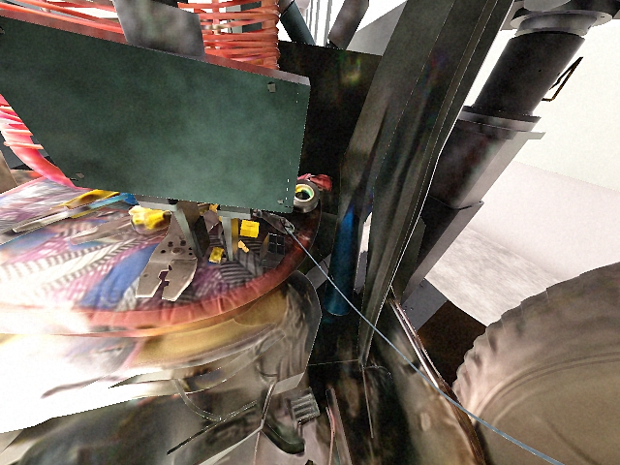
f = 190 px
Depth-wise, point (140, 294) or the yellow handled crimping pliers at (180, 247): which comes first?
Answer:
point (140, 294)
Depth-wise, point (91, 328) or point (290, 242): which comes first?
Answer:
point (91, 328)
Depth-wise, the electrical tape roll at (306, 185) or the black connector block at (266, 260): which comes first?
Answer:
black connector block
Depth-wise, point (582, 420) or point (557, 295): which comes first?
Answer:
point (582, 420)
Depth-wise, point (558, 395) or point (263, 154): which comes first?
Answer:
point (263, 154)
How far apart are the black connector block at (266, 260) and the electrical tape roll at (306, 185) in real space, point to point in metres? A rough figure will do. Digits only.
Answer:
0.17
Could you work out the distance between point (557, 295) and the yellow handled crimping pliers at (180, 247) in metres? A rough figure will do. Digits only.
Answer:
0.41
